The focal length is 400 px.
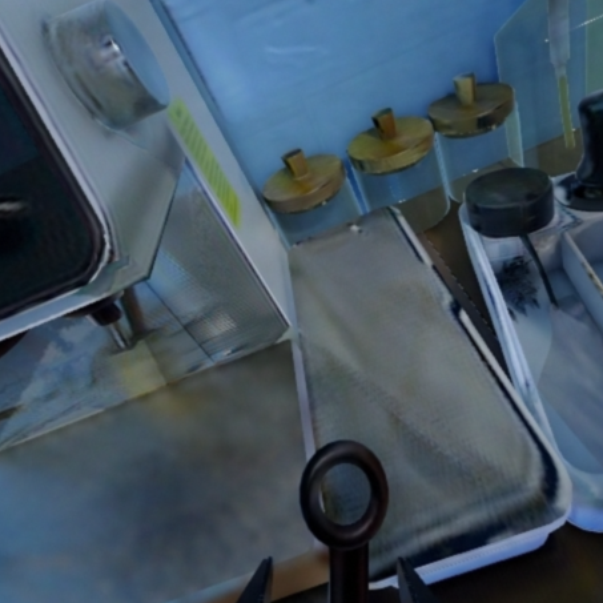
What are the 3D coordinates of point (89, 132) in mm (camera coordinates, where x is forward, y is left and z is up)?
(134, 73, 60)

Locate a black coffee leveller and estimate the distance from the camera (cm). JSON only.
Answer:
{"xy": [503, 214], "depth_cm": 29.5}

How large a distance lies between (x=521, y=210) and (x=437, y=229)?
0.460 ft

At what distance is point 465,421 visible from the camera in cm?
22.4

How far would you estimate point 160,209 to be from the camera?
0.168 m

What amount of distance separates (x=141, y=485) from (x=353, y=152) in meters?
0.333

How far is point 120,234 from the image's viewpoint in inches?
5.22

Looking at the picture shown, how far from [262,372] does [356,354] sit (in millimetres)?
83

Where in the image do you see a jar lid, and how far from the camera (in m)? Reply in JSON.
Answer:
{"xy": [294, 185], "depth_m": 0.399}

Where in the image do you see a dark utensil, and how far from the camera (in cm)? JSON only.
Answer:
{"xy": [353, 539], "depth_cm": 10.1}

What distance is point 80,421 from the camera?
0.373m

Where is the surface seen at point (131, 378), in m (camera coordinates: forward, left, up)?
(0.344, 0.134, -0.055)

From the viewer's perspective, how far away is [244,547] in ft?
0.822

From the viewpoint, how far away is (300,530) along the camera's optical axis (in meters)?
0.244

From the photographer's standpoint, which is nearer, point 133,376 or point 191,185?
point 191,185

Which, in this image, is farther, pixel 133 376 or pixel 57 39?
pixel 133 376

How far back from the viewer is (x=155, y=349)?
325mm

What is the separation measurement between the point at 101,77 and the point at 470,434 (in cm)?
22.9

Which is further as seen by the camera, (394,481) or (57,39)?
(394,481)

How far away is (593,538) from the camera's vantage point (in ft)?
0.752
